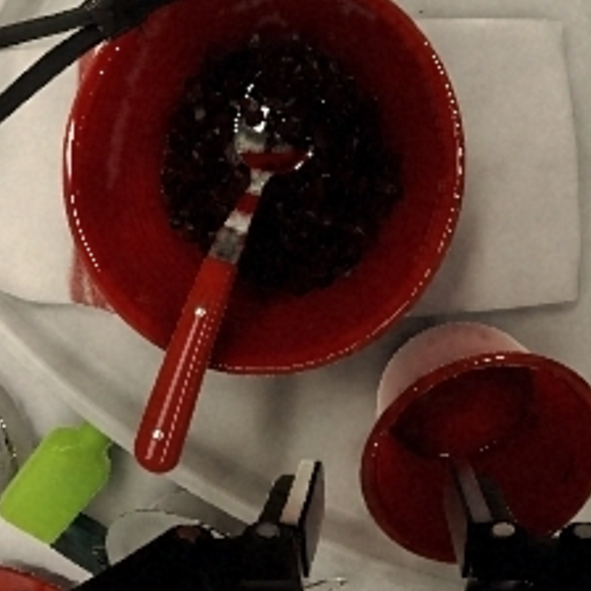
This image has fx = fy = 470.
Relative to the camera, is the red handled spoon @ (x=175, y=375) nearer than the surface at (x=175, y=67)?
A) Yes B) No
A
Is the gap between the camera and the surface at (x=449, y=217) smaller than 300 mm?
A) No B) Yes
B
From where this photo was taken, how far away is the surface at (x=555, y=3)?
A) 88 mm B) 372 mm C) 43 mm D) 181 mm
D
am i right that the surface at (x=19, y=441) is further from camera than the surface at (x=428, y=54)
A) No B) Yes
B
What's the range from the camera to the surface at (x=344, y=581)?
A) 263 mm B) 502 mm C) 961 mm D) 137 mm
A
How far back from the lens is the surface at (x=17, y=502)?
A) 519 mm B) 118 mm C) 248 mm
C
